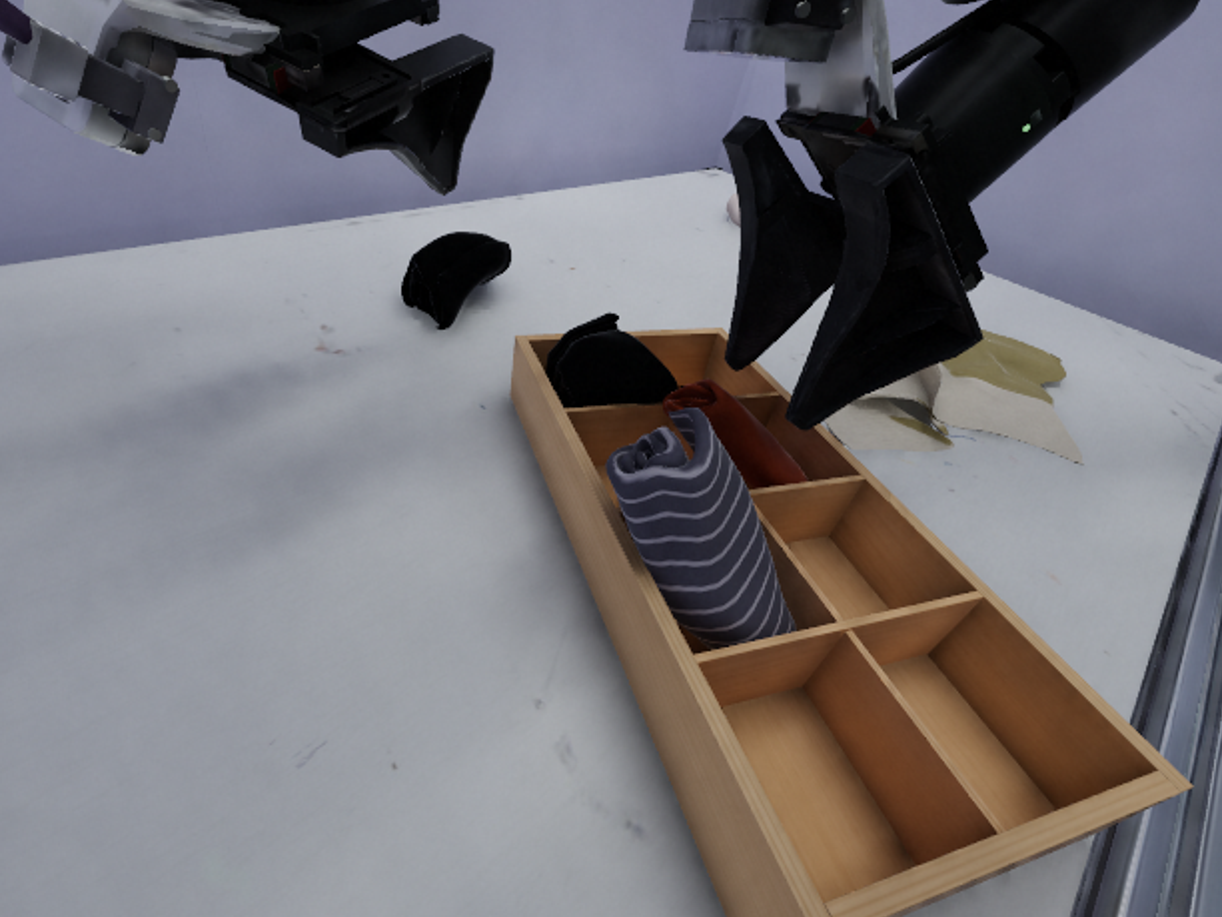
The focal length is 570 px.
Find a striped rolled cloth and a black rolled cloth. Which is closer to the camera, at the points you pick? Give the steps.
Striped rolled cloth: pixel (691, 556), depth: about 22.4 cm
Black rolled cloth: pixel (426, 282), depth: about 45.0 cm
Compare the depths: 22.4 < 45.0
Closer to the camera: striped rolled cloth
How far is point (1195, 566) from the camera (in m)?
0.362
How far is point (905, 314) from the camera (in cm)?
24.1
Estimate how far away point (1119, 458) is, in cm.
44.2
